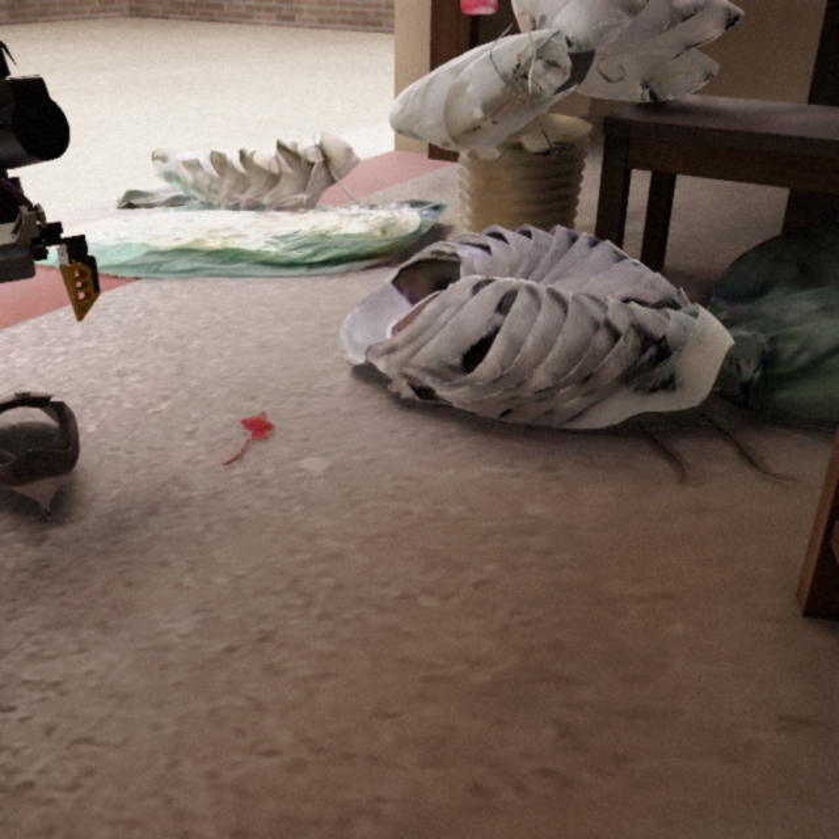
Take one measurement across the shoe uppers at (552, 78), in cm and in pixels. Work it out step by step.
Actual size ≈ 42.3 cm
Endpoints: (421, 78), (711, 78)
Apparent size = 711 − 421 = 290 px
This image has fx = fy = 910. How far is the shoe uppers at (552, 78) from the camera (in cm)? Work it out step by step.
Distance from the camera = focal length × actual size / apparent size = 910 × 42.3 / 290 = 132.7 cm
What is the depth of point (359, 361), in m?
1.214
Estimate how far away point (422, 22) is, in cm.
240.2
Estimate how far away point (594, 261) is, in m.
1.192
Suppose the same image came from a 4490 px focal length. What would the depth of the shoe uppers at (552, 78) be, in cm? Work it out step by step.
Distance from the camera = focal length × actual size / apparent size = 4490 × 42.3 / 290 = 654.9 cm
